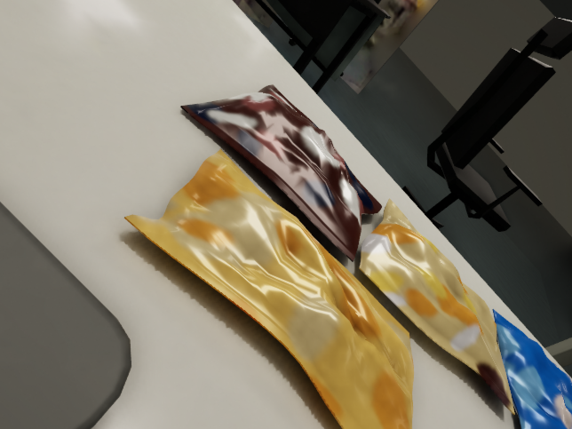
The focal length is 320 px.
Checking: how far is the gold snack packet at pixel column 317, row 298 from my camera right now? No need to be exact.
0.10 m
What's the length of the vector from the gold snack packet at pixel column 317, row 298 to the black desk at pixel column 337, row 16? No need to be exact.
1.65 m
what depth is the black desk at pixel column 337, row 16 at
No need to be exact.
1.44 m
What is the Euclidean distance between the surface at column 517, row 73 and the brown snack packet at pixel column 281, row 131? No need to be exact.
1.65 m
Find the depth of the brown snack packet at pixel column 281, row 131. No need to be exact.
0.15 m
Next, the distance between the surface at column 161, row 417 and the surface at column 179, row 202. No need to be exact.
0.06 m
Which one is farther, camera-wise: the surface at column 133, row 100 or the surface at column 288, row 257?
the surface at column 133, row 100
